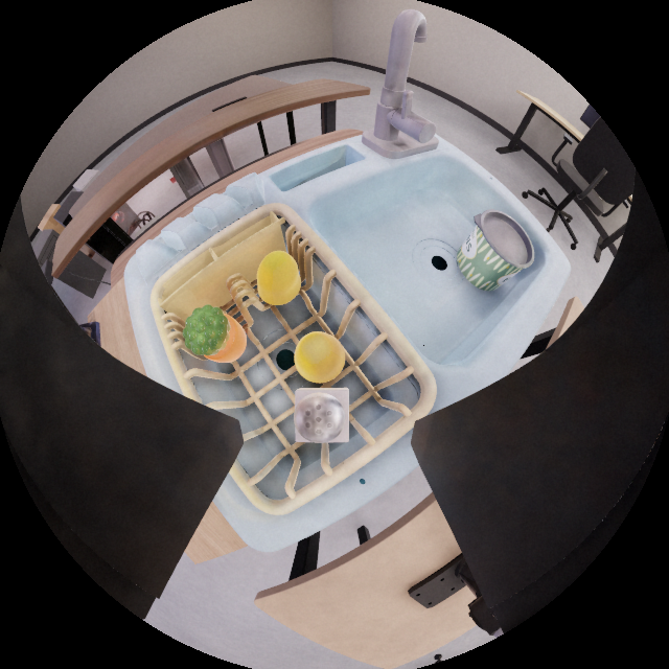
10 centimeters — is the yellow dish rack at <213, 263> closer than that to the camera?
No.
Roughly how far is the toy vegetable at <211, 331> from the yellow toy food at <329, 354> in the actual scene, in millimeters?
74 millimeters
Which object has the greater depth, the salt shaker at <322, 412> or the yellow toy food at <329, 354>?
The yellow toy food is more distant.
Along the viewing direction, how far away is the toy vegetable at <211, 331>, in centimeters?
Somewhere near 12.6 centimeters.
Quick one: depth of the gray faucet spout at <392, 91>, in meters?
It's about 0.127 meters away.
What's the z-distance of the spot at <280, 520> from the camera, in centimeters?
Approximately 11.0 centimeters.
